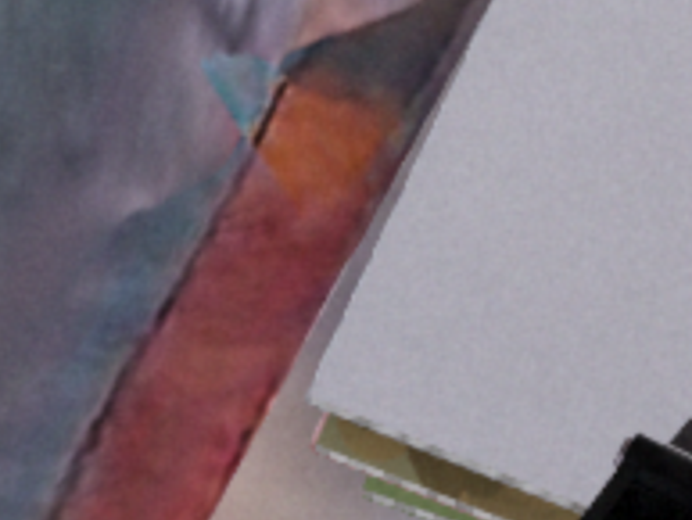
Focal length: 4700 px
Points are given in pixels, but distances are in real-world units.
Based on this photo, what's the distance between the point at (510,23) and the point at (306,399)? Answer in a sentence.
The distance is about 3.0 inches.
Based on this photo, what's the distance between the point at (571,34) and the point at (643,328)? Answer in a sentence.
The distance is about 2.2 inches.
Based on this photo, what's the distance between the point at (403,381) and the point at (478,138)? Answer in a sentence.
The distance is about 1.8 inches.
I'd like the distance from the camera to the point at (629,166). Tell me briefly.
Close to 31.4 inches.
Find the depth of the point at (571,34). Tell me briefly.
Approximately 31.8 inches.
In this picture, how far from the camera is the point at (403,381)? Tell me briefly.
Around 30.9 inches.
How far from the camera would you say the point at (306,399) is? Tell me briefly.
31.0 inches.
